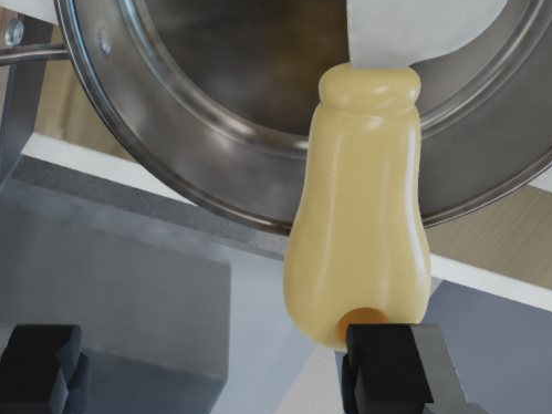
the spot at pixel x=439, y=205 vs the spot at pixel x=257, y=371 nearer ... the spot at pixel x=439, y=205
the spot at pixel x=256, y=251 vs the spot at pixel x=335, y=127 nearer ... the spot at pixel x=335, y=127
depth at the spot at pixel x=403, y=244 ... 10 cm
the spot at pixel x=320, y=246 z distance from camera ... 10 cm
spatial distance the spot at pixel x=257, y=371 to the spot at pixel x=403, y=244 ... 64 cm
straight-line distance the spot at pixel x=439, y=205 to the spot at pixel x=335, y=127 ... 4 cm
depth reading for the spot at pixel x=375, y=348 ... 9 cm
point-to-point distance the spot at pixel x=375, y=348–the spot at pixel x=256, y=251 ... 52 cm
